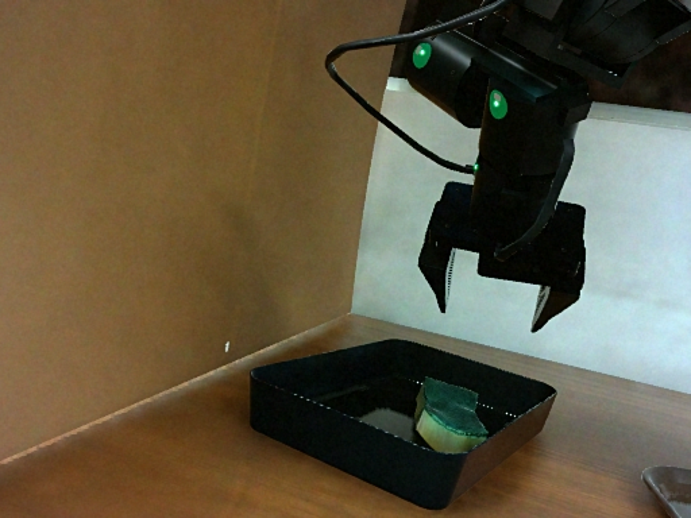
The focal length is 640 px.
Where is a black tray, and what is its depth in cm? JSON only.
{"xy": [359, 412], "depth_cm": 57.7}
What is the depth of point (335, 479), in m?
0.444
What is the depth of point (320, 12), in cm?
71.4
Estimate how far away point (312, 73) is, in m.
0.730
